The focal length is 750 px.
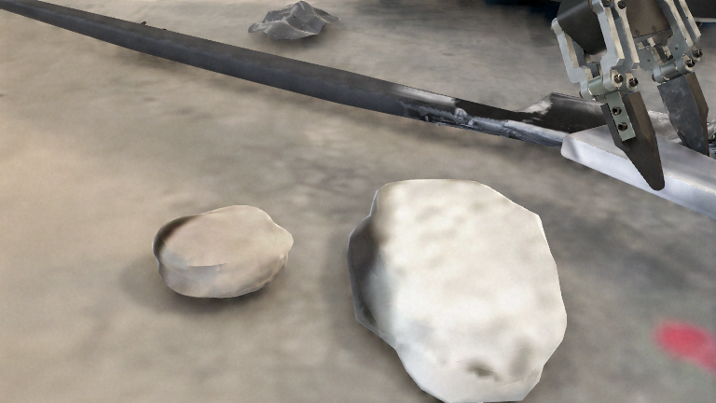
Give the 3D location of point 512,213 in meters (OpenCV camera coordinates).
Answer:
(0.087, 0.007, 0.420)

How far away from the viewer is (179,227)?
40.6 centimetres

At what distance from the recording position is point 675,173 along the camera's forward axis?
1.460ft

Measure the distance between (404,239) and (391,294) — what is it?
3.7 cm

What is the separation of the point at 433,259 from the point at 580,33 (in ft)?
0.563

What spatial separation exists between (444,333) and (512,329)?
3.2 cm

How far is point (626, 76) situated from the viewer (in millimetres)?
434

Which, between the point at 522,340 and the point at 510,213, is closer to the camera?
the point at 522,340

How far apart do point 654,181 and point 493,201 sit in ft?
0.327

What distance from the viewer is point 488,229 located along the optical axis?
1.314 ft

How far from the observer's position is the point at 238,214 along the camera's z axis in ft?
1.406

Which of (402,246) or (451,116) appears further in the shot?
(451,116)

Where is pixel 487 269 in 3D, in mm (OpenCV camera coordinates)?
(65, 34, 377)

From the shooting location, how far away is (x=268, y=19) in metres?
0.841

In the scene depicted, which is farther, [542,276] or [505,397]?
[542,276]

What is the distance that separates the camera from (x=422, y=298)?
1.208 ft

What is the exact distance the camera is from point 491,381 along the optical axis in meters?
0.347
